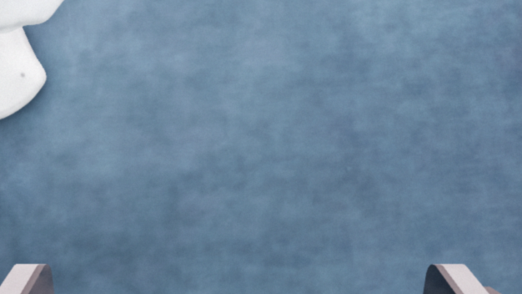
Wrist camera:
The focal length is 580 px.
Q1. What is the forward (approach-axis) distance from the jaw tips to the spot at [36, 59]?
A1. About 28.2 centimetres.

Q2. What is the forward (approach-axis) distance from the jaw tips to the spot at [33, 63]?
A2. About 27.5 centimetres.

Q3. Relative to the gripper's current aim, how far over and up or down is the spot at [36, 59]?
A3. 12.9 centimetres left and 1.1 centimetres up.

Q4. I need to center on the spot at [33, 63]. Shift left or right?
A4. Left.

